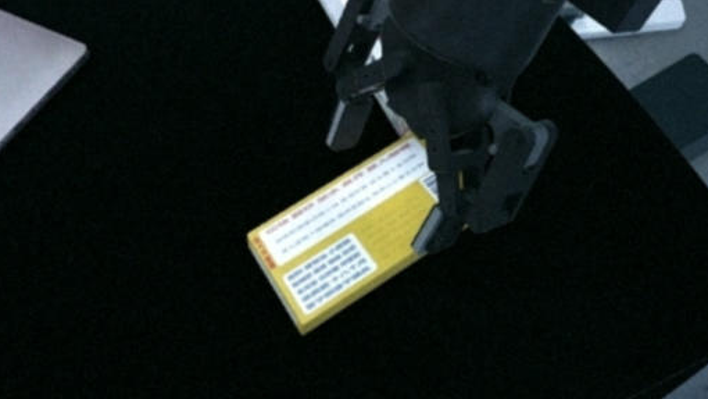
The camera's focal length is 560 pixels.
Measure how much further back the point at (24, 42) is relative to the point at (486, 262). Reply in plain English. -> The additional distance from the camera to the point at (24, 42), beyond the point at (486, 262), is 116 millimeters.
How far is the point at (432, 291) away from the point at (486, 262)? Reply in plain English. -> As the crow flies, the point at (432, 291) to the point at (486, 262) is 40 millimeters.
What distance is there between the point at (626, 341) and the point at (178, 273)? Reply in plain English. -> In the real scene, the point at (626, 341) and the point at (178, 273) are separated by 280 millimeters, point to point.
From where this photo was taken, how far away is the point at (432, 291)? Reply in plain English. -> Looking through the camera, the point at (432, 291) is about 350 millimeters away.
